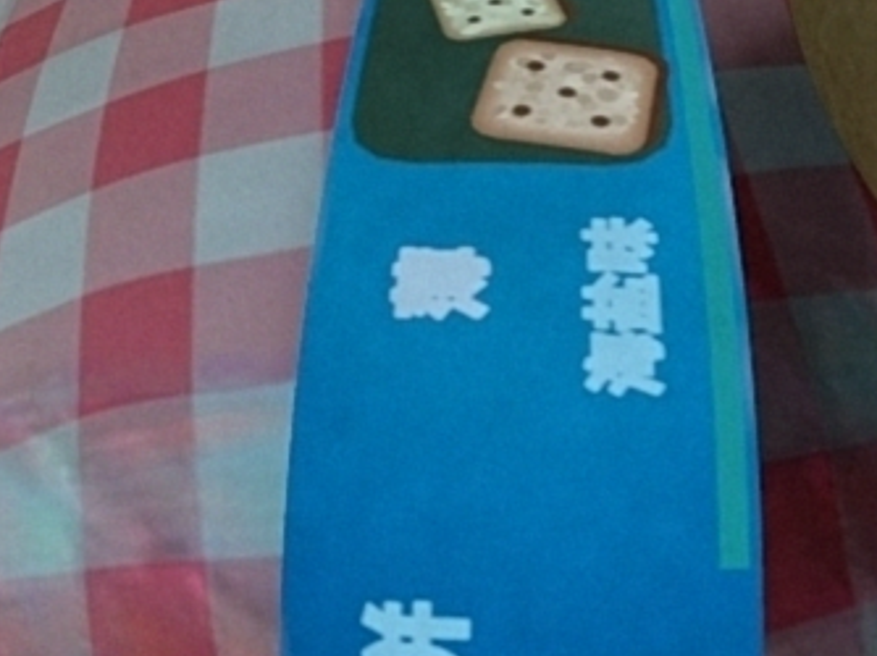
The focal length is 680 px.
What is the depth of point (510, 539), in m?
0.070
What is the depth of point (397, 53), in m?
0.086
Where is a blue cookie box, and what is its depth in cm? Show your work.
Pixel: (513, 326)
Endpoints: (289, 452), (756, 452)
Span in pixels = 756 - 289 = 467 px
True span: about 5.2 cm
Distance = focal length * true span / span in pixels = 680 * 5.2 / 467 = 7.6 cm
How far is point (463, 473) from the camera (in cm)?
7.2
